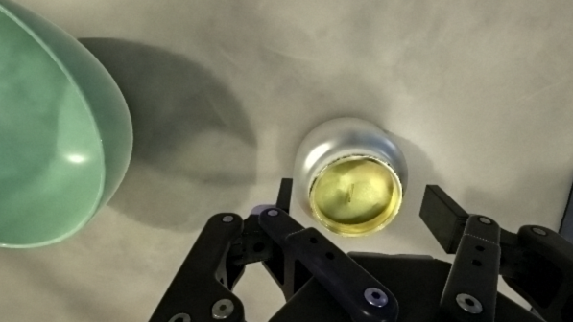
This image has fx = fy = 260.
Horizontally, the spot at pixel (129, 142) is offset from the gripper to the left.
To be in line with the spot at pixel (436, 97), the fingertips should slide 6.5 cm right.
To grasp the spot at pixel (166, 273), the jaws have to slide left.
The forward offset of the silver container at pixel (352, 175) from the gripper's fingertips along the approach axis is 0.7 cm.
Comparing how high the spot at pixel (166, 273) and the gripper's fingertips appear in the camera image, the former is lower.
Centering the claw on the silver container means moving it 0.2 cm left and 0.6 cm up.
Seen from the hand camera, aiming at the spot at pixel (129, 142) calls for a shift up.
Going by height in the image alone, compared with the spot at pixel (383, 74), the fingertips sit lower.
